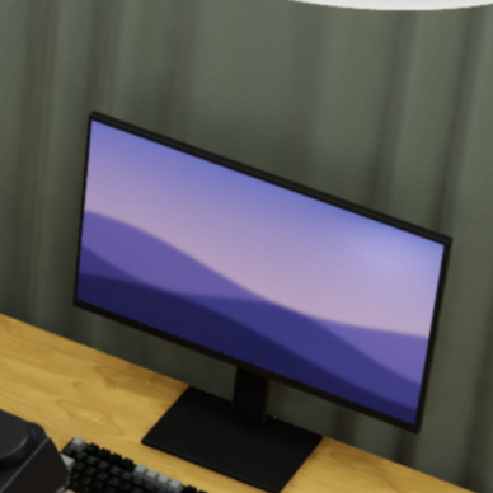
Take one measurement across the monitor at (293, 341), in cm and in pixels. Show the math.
Real span ≈ 54.9 cm
Edge pixels: (76, 264), (428, 389)
Apparent span = √((428 − 76)² + (389 − 264)²) = 374 px
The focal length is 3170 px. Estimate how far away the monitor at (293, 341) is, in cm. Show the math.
Distance from the camera = focal length × real span ÷ apparent span = 3170 × 54.9 ÷ 374 = 465.3 cm
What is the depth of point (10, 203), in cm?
474.4
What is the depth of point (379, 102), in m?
4.39
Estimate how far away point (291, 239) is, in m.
4.36
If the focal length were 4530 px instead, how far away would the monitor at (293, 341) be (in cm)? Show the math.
Distance from the camera = focal length × real span ÷ apparent span = 4530 × 54.9 ÷ 374 = 665.0 cm
